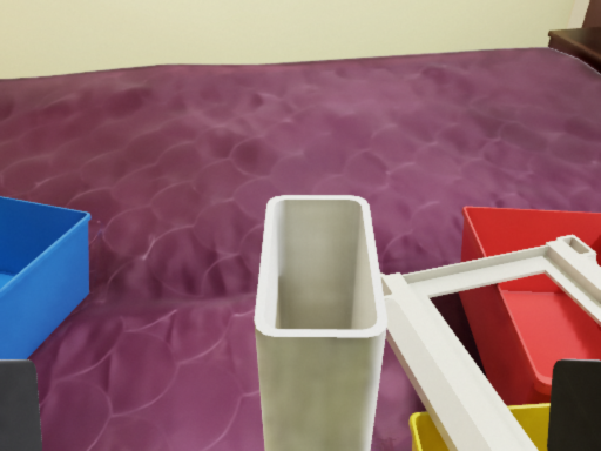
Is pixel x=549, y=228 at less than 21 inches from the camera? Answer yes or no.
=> no
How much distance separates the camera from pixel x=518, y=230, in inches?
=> about 32.0 inches
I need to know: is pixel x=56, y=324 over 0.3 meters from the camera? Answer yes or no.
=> yes
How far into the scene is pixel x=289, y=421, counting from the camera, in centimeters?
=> about 9.2 centimeters
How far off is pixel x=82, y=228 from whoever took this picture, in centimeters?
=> about 80.9 centimeters
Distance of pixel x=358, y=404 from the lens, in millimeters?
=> about 89 millimeters
